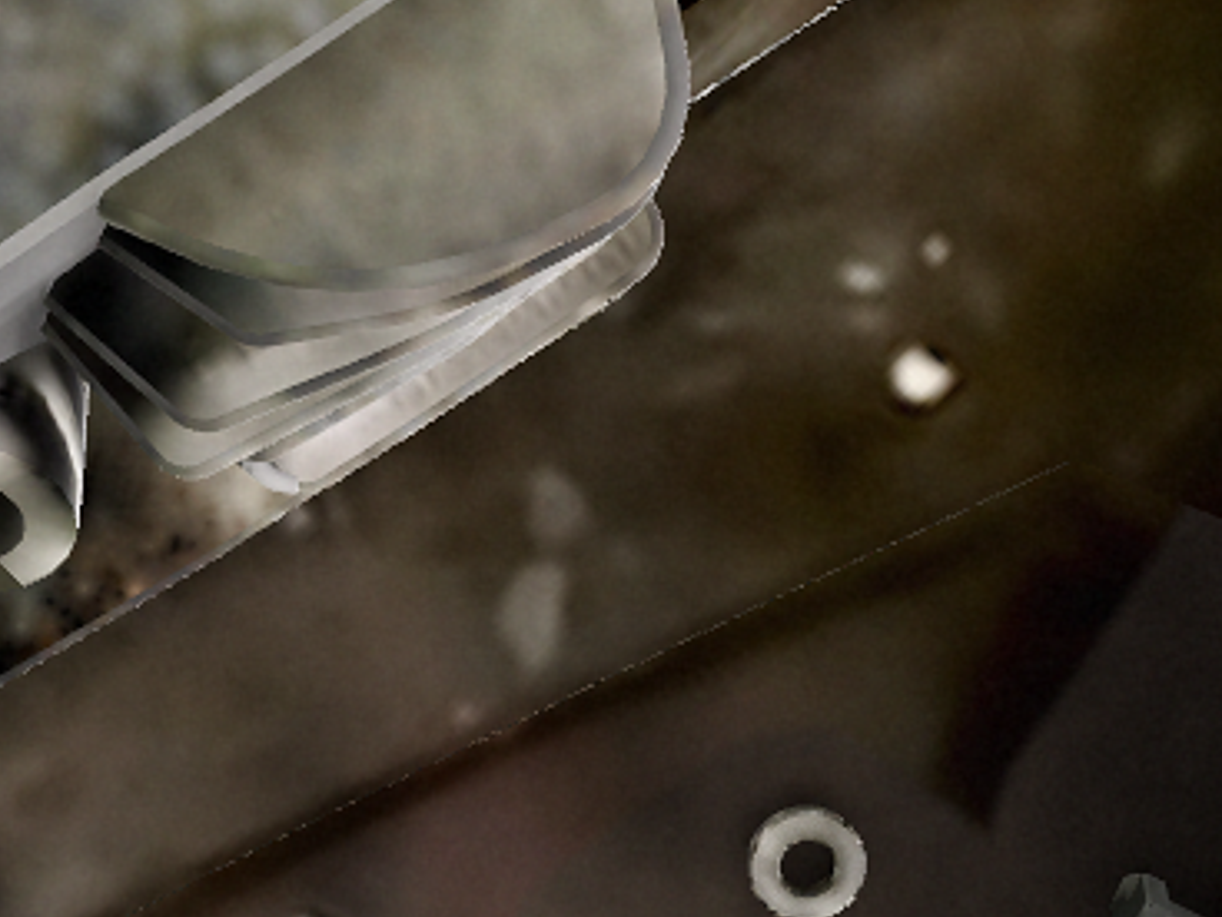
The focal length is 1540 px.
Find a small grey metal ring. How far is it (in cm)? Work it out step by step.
Pixel: (772, 838)
Endpoints: (747, 863), (865, 863)
Apparent span = 865 − 747 = 118 px
Real span ≈ 1.5 cm
Distance from the camera = focal length × real span / apparent span = 1540 × 1.5 / 118 = 19.6 cm
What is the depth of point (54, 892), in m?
0.204
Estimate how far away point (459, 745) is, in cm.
20.0
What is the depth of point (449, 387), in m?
0.150
